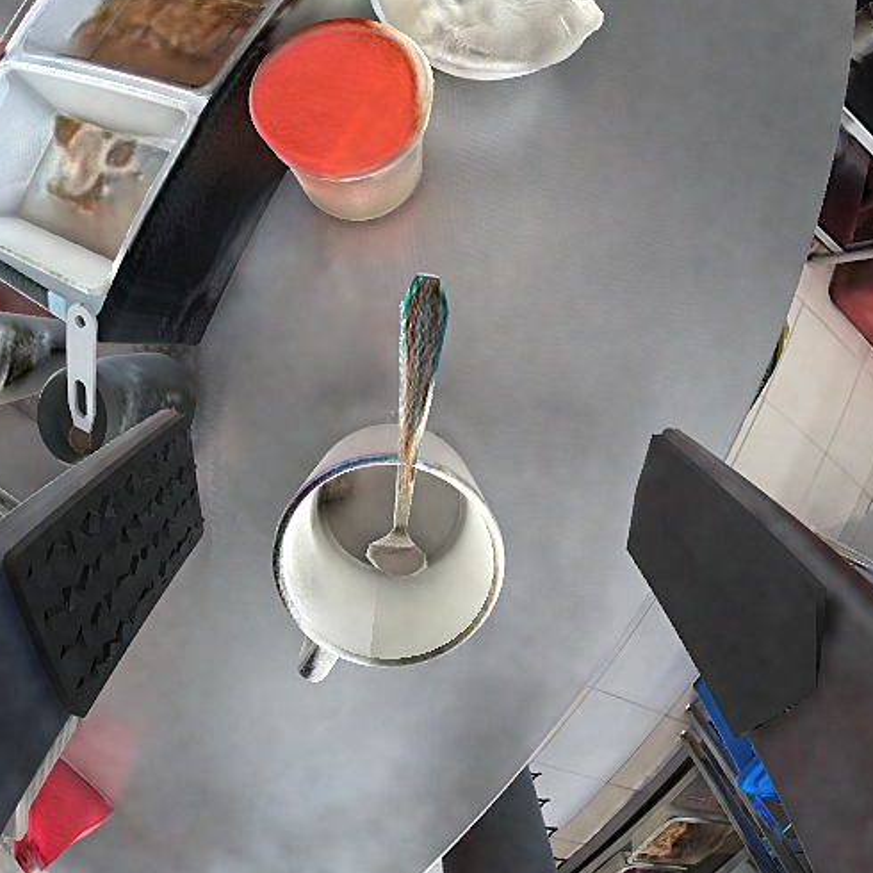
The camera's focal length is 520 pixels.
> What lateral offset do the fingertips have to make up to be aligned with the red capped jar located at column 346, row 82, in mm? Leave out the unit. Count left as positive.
27
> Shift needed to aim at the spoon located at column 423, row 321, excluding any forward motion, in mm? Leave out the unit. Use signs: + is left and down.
[-1, -23]
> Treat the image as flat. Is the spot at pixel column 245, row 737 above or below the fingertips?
below
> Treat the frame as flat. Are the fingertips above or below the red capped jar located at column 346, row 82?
below
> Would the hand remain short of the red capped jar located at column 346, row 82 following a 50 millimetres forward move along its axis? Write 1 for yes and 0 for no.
1
